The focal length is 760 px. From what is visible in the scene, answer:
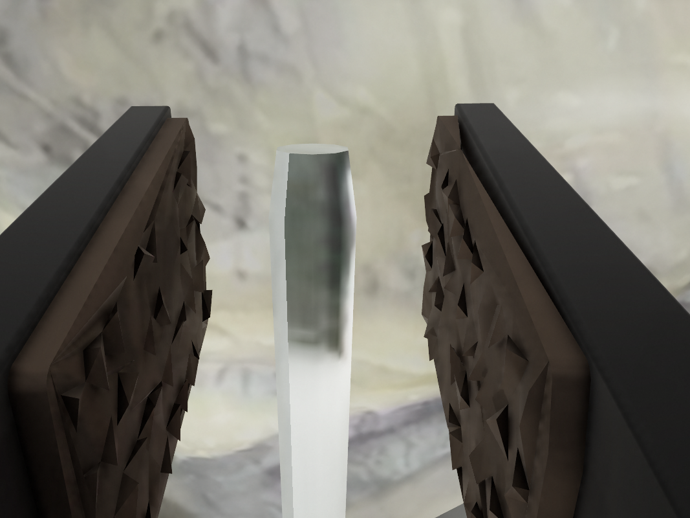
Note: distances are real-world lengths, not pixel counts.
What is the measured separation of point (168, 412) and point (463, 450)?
2.5cm

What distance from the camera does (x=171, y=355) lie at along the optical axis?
2.52 inches

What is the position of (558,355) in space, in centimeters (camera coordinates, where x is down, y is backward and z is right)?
(0.5, -3.9, 1.1)

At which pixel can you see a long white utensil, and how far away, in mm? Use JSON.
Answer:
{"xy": [319, 230], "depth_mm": 79}

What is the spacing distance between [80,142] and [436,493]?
0.144 m

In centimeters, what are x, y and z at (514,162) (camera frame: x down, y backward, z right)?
(-0.8, -6.2, 1.4)

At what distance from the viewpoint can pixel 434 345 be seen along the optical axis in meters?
0.077

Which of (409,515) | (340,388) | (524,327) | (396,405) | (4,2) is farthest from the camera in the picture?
(409,515)

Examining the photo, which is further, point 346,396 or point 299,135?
point 299,135

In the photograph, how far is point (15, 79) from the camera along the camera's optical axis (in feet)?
0.612

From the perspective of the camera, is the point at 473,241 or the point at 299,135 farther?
the point at 299,135

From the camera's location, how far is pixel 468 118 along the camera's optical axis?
0.241 ft

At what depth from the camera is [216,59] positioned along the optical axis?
0.185 meters

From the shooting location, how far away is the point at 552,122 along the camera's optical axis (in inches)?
7.33

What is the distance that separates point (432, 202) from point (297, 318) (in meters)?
0.019

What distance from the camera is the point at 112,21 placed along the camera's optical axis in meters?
0.182

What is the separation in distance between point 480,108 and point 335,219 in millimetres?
18

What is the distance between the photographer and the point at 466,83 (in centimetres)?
18.1
